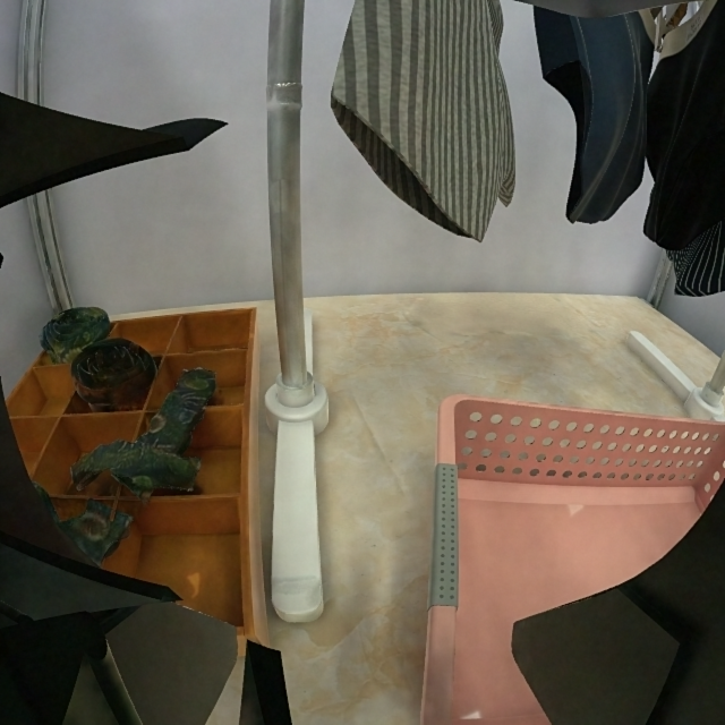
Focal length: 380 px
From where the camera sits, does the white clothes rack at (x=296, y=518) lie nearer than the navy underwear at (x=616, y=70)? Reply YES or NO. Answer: NO.
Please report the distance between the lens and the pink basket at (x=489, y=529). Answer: 24.3cm.
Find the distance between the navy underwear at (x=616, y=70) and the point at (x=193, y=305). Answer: 57.1cm.
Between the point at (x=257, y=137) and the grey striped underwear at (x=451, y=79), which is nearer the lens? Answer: The grey striped underwear at (x=451, y=79).
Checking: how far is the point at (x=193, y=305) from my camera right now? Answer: 53.2cm.
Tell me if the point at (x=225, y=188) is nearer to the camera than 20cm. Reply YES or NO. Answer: NO.
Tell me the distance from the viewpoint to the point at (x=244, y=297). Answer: 54.4cm.
